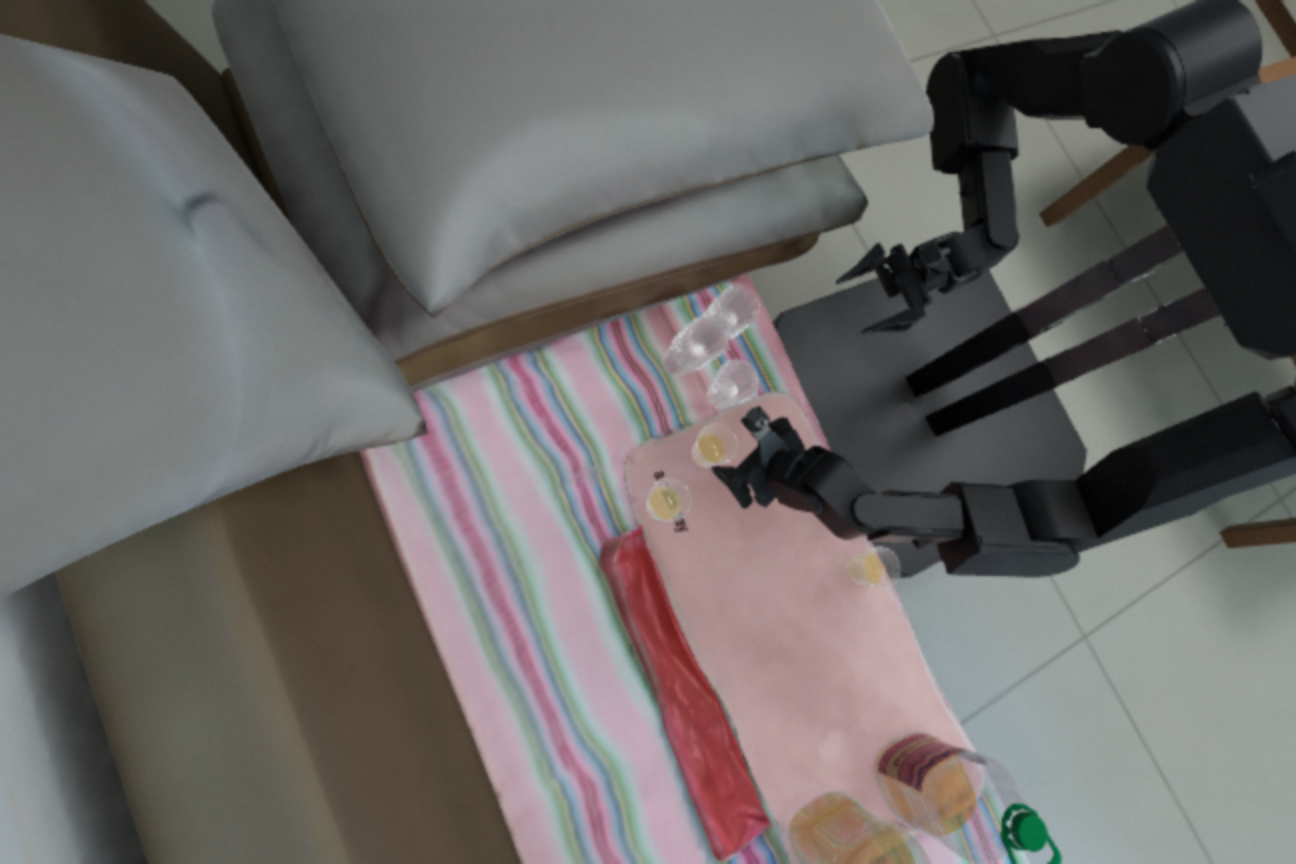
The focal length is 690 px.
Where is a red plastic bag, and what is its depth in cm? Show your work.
Location: (635, 567)
Edge pixels: (617, 536), (745, 847)
Apparent size = √((745 - 617)² + (847 - 536)²) = 336 px
Real size ≈ 48.2 cm
Distance = focal length × real size / apparent size = 690 × 48.2 / 336 = 99.0 cm
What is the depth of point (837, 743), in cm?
107.5
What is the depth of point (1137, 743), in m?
1.684
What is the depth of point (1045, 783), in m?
1.607
